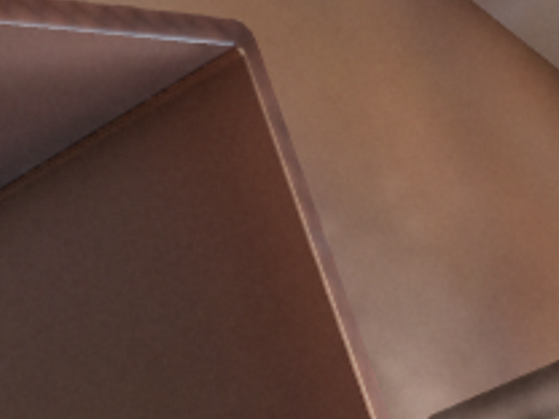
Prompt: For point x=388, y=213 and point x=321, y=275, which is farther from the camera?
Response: point x=388, y=213

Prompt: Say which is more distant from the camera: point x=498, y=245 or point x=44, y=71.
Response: point x=498, y=245

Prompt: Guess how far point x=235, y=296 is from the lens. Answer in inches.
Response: 17.7

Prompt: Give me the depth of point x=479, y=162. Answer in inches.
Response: 46.5

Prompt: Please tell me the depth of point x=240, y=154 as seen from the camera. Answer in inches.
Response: 17.6

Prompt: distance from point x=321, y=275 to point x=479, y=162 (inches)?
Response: 29.7

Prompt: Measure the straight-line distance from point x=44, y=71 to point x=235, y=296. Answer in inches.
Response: 2.8

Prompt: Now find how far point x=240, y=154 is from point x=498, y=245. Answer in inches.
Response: 28.5

